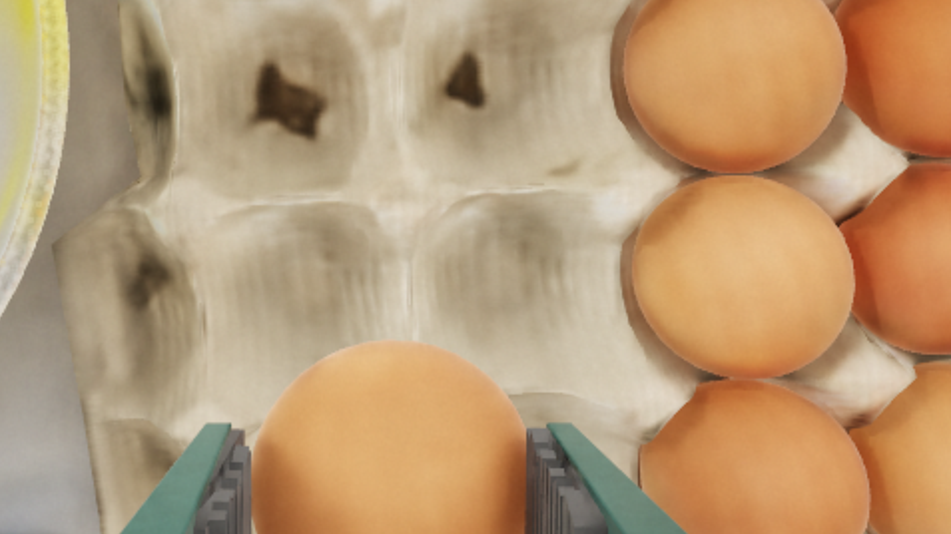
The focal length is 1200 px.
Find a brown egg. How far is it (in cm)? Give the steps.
Location: (756, 311)
Edge pixels: (632, 277), (852, 277)
Size in pixels = 852 - 632 = 220 px
True size ~ 4.7 cm
Depth = focal length * true size / size in pixels = 1200 * 4.7 / 220 = 25.6 cm
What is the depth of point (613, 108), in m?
0.273
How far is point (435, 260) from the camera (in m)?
0.293
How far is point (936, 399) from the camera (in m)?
0.269
